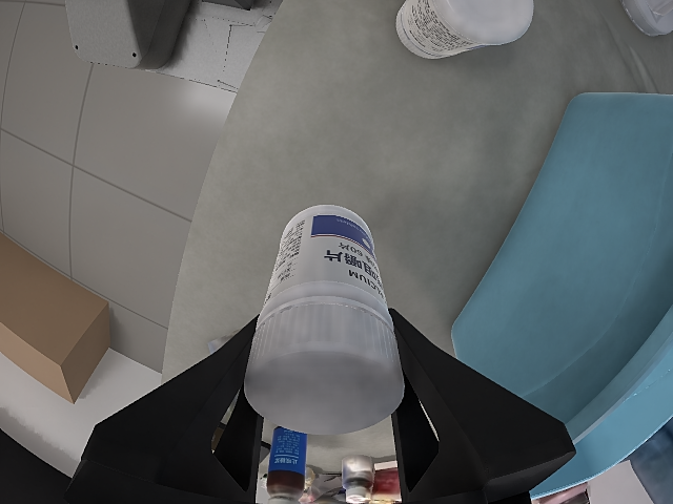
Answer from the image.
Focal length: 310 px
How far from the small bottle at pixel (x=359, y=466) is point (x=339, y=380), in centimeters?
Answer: Around 43.6 centimeters.
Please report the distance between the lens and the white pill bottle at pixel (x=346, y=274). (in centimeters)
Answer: Around 9.2 centimeters.
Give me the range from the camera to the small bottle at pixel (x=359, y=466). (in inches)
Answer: Around 15.4 inches.
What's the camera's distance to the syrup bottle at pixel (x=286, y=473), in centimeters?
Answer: Around 29.6 centimeters.
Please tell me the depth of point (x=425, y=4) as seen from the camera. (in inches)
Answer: Around 3.9 inches.
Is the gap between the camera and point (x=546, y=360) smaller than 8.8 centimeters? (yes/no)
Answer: No.
